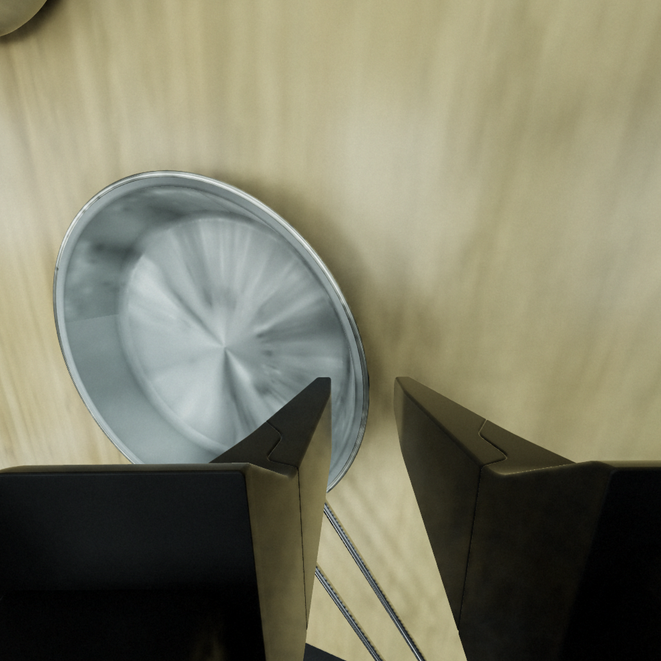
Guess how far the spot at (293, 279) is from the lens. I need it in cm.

Its depth is about 12.2 cm.

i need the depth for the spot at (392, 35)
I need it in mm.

Close to 92 mm.

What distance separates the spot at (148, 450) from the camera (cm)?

I'd estimate 15.3 cm.

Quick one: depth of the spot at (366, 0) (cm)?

9.1 cm, roughly.

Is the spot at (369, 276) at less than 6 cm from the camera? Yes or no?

no

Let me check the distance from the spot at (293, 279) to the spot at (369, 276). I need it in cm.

Around 2.6 cm, point to point.

